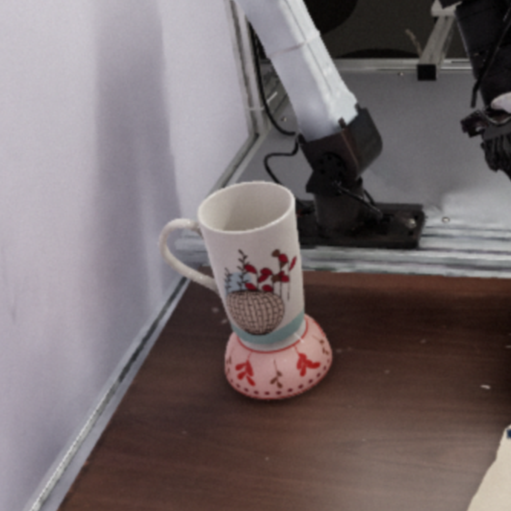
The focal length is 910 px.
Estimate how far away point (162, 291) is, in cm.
115.1
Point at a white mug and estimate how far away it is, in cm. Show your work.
Location: (259, 285)
Opposite edges: (223, 188), (238, 336)
Apparent size = sqrt((238 - 223)^2 + (336 - 188)^2) = 149 px
Actual size ≈ 14.6 cm
Distance = focal length * actual size / apparent size = 910 * 14.6 / 149 = 89.2 cm
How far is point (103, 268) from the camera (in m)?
1.008
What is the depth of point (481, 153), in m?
1.271
